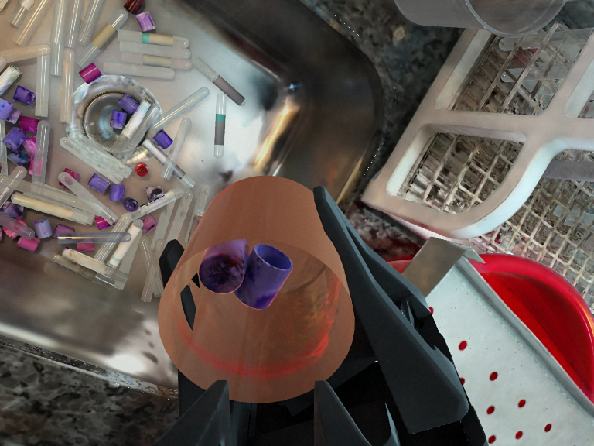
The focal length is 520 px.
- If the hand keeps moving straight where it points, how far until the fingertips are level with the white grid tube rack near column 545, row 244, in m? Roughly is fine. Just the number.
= 0.34
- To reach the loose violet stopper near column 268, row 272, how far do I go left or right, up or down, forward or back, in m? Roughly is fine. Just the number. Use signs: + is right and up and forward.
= [0.00, 0.01, 0.06]
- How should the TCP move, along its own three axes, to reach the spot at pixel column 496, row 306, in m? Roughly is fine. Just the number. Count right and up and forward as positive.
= [0.17, -0.13, 0.26]
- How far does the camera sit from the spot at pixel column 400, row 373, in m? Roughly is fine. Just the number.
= 0.16
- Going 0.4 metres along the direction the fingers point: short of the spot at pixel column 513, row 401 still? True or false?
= false
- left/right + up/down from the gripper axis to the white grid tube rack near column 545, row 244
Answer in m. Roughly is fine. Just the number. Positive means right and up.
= [0.24, -0.12]
